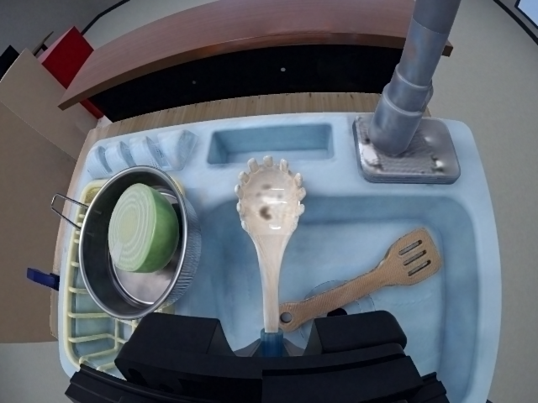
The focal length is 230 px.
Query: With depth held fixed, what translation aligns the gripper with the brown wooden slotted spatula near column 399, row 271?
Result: right: 107mm; up: 29mm
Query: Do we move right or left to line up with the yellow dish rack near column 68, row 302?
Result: left
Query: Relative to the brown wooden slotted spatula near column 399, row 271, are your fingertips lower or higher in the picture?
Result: lower
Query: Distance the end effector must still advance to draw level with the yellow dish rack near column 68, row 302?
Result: 7mm
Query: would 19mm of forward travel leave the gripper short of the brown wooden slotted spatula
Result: yes
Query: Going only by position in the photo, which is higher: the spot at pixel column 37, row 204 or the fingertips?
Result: the spot at pixel column 37, row 204
